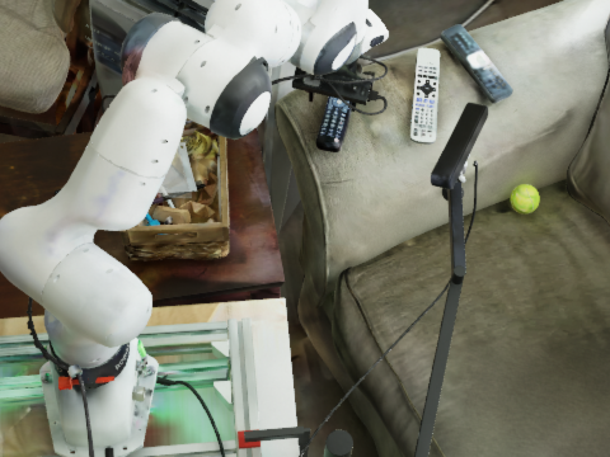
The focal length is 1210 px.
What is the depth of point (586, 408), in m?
2.331
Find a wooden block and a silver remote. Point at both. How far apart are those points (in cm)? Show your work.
Wooden block: at (160, 211), depth ≈ 230.2 cm
Silver remote: at (422, 79), depth ≈ 235.6 cm
Offset across the image ≈ 56.2 cm
Depth offset = 235.6 - 230.2 = 5.4 cm
Straight-line distance = √(offset across the image² + depth offset²) = √(56.2² + 5.4²) = 56.5 cm
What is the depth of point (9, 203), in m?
2.336
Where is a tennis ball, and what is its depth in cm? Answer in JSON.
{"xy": [530, 201], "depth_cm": 253.0}
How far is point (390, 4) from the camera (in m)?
3.379
